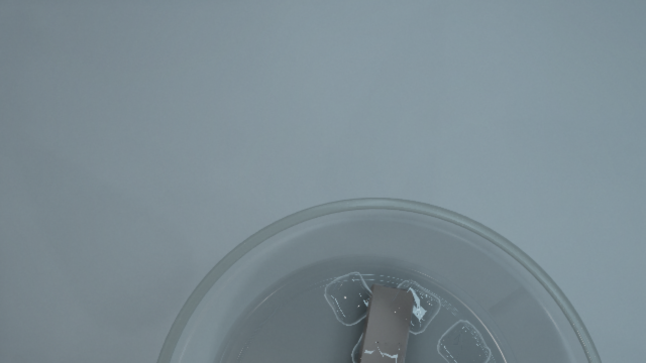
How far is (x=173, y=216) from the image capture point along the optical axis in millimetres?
330

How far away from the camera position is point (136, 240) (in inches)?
12.86

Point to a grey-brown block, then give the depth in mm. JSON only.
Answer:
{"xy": [379, 315], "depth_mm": 304}

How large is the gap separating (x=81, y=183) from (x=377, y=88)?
0.147 m

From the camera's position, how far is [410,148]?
1.114 ft

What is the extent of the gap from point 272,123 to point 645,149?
178 millimetres

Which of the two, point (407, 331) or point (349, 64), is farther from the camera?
point (349, 64)

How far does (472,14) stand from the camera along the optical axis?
359 mm

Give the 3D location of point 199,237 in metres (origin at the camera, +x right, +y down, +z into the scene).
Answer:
(-0.056, 0.026, 0.327)

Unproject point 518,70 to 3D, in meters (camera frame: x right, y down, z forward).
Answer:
(0.096, -0.055, 0.351)

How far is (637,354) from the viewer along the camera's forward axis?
31.4cm

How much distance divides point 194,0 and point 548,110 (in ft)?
0.601

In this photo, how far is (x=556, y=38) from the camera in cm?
35.6

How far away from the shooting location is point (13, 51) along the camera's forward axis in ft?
1.157

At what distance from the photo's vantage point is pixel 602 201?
0.333m

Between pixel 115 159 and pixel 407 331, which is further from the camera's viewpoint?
pixel 115 159

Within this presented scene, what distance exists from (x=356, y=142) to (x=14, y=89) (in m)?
0.167
